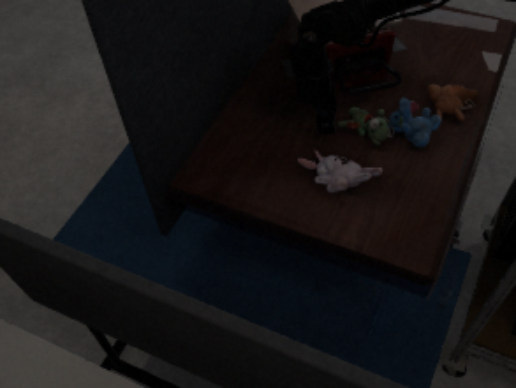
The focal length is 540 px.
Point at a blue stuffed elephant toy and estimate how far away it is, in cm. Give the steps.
Location: (423, 129)
Edges: (396, 109), (431, 132)
Apparent span = sqrt((431 - 396)^2 + (132 - 109)^2) = 42 px
True span ≈ 6.4 cm
Distance from the camera = focal length * true span / apparent span = 540 * 6.4 / 42 = 82.3 cm
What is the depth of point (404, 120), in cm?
81.9
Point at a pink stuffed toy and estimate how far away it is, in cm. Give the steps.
Location: (337, 175)
Edges: (333, 192), (342, 157)
Apparent span = sqrt((342 - 333)^2 + (192 - 157)^2) = 36 px
True span ≈ 5.4 cm
Distance from the camera = focal length * true span / apparent span = 540 * 5.4 / 36 = 81.0 cm
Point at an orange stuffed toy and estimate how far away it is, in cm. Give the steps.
Location: (451, 97)
Edges: (433, 101), (475, 104)
Apparent span = sqrt((475 - 433)^2 + (104 - 101)^2) = 42 px
True span ≈ 6.3 cm
Distance from the camera = focal length * true span / apparent span = 540 * 6.3 / 42 = 81.0 cm
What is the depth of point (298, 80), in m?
0.757
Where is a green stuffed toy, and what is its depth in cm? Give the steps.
Location: (375, 134)
Edges: (348, 113), (393, 133)
Apparent span = sqrt((393 - 348)^2 + (133 - 113)^2) = 49 px
True span ≈ 7.9 cm
Distance from the camera = focal length * true span / apparent span = 540 * 7.9 / 49 = 87.1 cm
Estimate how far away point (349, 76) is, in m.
0.873
